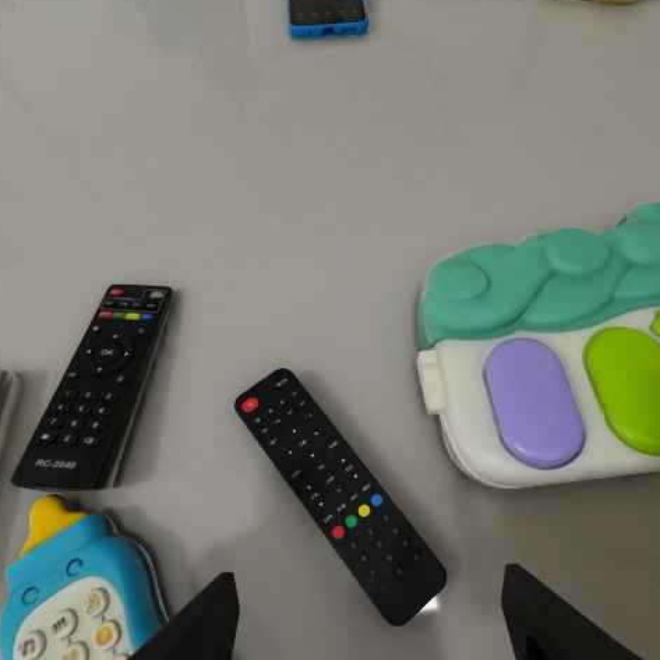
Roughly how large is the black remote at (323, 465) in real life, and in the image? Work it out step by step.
Physical span ≈ 15.1 cm
Opposite edges: (261, 379), (424, 606)
Apparent span = √((424 - 261)² + (606 - 379)²) = 279 px
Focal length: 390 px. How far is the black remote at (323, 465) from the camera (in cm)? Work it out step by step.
Distance = focal length × physical span / apparent span = 390 × 15.1 / 279 = 21.1 cm
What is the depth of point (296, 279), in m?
0.288
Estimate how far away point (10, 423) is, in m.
0.250
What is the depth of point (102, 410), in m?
0.229
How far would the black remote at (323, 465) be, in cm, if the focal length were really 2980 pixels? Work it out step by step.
Distance = focal length × physical span / apparent span = 2980 × 15.1 / 279 = 161.3 cm
